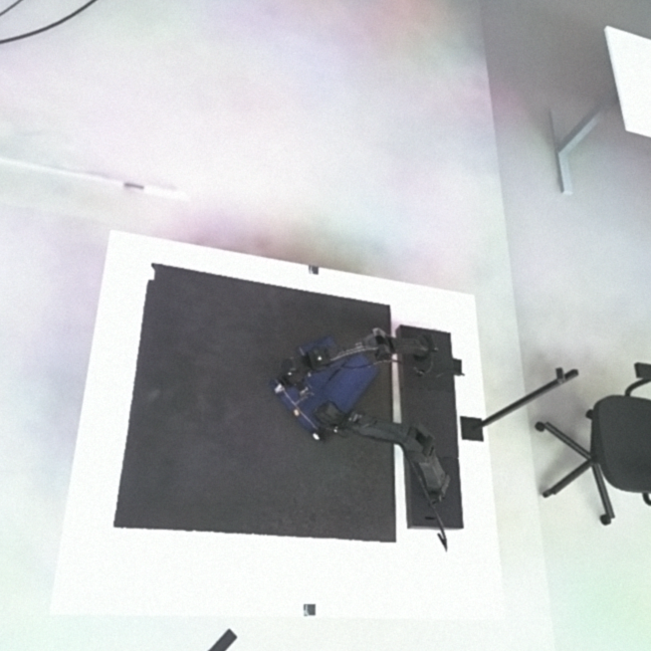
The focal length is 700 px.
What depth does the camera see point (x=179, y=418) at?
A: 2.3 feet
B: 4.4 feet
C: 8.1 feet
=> C
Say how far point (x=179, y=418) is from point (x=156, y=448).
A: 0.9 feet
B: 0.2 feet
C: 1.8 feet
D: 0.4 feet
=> D
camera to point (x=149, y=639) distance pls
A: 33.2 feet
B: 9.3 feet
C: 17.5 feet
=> B
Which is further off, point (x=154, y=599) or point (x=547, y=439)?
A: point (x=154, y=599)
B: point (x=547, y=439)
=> B
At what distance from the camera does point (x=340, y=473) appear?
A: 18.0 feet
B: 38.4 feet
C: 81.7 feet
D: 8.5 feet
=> D
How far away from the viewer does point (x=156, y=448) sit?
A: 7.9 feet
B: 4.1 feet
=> A
